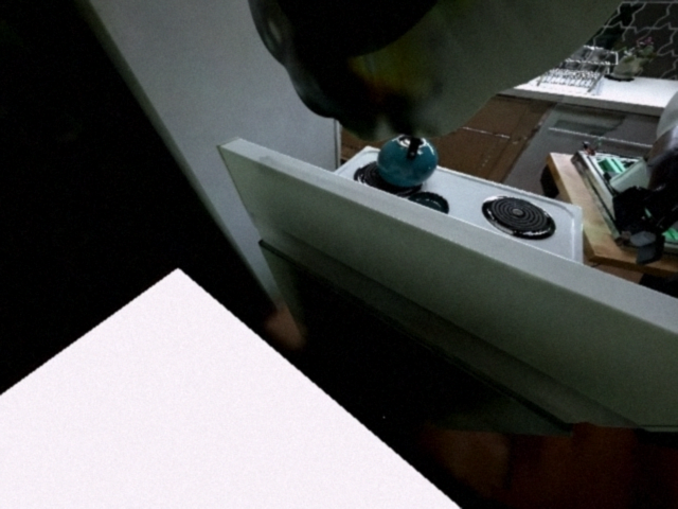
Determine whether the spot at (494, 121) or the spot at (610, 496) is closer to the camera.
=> the spot at (610, 496)
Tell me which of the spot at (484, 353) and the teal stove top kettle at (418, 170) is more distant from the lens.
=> the teal stove top kettle at (418, 170)
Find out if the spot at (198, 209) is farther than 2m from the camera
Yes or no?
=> no
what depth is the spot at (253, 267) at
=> roughly 0.981m
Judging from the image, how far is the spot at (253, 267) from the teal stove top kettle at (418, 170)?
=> roughly 0.790m
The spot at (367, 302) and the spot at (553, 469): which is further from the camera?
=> the spot at (553, 469)
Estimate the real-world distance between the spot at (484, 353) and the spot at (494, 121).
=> roughly 1.726m
